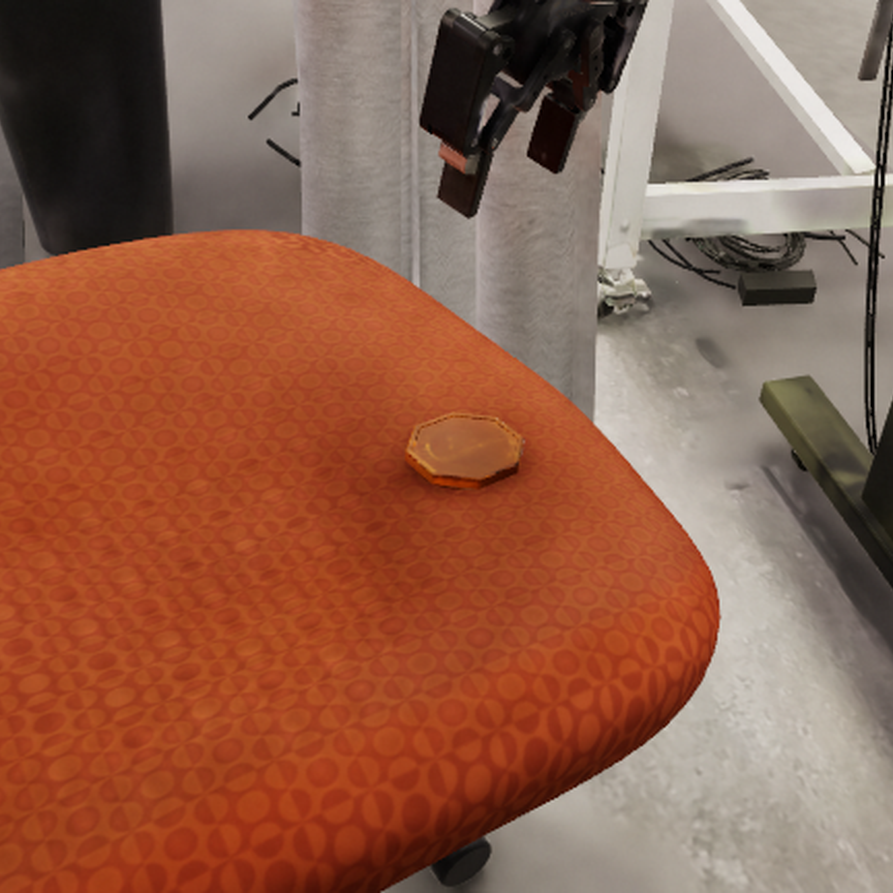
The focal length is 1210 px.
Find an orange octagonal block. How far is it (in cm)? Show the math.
Position in the image: (470, 462)
Edge pixels: (409, 444), (520, 456)
Span in the image = sqrt((520 - 409)**2 + (456 - 444)**2) = 112 px
Real span ~ 6.4 cm
Distance = focal length * real span / span in the image = 1210 * 6.4 / 112 = 69.1 cm
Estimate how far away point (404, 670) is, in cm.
54.8
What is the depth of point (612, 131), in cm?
164.0
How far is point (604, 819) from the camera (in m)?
1.17
